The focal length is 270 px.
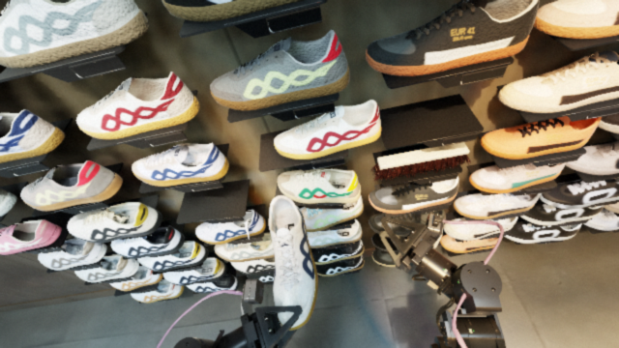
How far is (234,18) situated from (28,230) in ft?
3.311

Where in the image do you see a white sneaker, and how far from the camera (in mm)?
(334, 135), 595 mm

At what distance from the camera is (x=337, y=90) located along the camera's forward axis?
49.4 cm

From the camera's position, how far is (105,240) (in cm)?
81.2

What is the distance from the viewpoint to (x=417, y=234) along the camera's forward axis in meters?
0.492

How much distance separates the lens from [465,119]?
61.9cm

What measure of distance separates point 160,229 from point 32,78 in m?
0.556

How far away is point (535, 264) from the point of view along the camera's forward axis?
132.2 cm

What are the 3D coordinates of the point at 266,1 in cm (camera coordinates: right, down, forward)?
(-5.9, -23.5, 37.0)

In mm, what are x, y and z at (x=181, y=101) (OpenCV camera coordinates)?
(-239, -135, 507)

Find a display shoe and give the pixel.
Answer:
[468, 24]

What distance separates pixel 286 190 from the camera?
776mm

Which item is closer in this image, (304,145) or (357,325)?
(304,145)

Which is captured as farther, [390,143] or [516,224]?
[516,224]

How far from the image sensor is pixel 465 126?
1.992ft

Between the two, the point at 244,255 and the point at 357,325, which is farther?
the point at 357,325

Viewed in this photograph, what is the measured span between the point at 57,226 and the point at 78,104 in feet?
1.635

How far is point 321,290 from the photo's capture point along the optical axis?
4.706ft

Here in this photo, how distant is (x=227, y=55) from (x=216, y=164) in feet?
0.787
